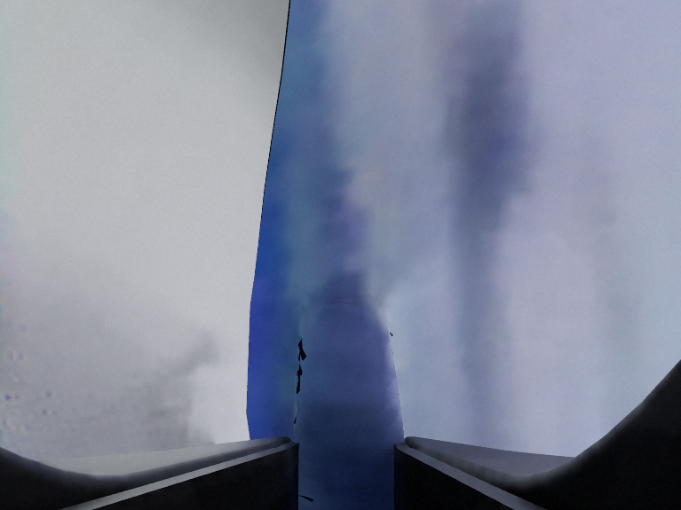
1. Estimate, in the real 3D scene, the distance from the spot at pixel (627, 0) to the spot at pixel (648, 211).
About 2.6 centimetres, straight-line.
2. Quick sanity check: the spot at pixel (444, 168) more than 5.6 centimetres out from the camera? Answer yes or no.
Yes
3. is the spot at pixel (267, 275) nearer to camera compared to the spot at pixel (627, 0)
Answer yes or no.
Yes
